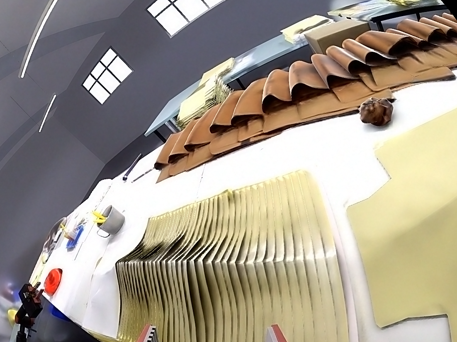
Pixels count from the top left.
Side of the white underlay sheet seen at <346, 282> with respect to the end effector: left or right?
Right

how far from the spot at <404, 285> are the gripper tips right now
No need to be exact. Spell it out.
Thirty-one centimetres

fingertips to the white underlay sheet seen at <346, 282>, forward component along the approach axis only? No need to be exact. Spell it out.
Sixteen centimetres

